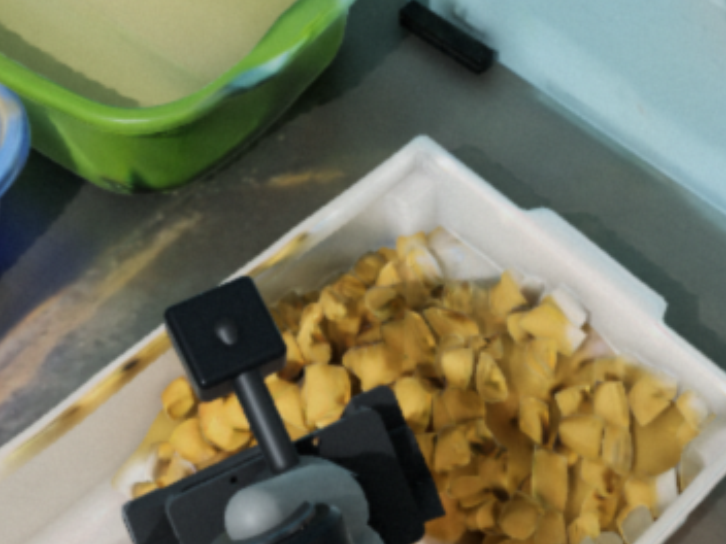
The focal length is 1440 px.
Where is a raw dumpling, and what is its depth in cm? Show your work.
Pixel: (553, 489)
Opposite edges: (549, 451), (549, 508)
Span in the image = 508 - 451 = 57 px
Actual span ~ 3.3 cm
Distance = focal length * actual span / span in the image = 1440 * 3.3 / 57 = 83.4 cm
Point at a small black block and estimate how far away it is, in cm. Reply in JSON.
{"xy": [479, 52], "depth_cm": 112.0}
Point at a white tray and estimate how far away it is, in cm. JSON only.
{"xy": [613, 301], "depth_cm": 89.0}
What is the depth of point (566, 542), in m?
0.821
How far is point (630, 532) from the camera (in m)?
0.823
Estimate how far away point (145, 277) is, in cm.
101.1
